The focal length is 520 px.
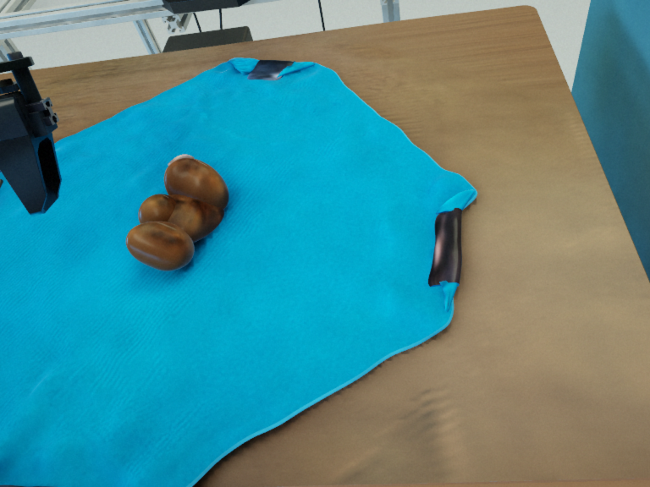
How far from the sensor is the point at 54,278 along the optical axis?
1.051 ft

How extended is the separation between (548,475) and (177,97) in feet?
1.189

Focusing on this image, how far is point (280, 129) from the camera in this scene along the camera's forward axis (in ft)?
1.215

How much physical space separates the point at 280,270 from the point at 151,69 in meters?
0.264

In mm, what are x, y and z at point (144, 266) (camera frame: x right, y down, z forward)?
(-106, 14, 314)

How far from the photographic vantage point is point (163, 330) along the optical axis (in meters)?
0.279

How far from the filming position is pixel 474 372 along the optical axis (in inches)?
9.32

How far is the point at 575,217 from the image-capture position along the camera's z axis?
27.9 cm

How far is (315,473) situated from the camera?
22.3cm

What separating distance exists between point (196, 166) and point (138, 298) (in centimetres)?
8.4

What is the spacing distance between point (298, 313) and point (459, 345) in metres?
0.083

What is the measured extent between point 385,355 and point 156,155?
0.226m

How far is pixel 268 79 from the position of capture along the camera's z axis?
1.343ft

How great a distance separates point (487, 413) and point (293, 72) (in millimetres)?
296

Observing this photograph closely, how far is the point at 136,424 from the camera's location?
0.818ft

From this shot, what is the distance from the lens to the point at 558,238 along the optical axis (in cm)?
27.3

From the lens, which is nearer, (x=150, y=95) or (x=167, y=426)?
(x=167, y=426)

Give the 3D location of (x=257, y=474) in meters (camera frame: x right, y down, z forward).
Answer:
(-0.029, 0.100, 0.228)

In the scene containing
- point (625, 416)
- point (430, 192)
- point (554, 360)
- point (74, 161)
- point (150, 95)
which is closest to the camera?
point (625, 416)

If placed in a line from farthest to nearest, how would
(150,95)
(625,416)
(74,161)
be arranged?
1. (150,95)
2. (74,161)
3. (625,416)

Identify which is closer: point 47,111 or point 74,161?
point 47,111

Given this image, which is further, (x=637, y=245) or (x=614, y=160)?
(x=614, y=160)

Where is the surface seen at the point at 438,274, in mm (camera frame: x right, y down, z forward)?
(59, 16, 267)
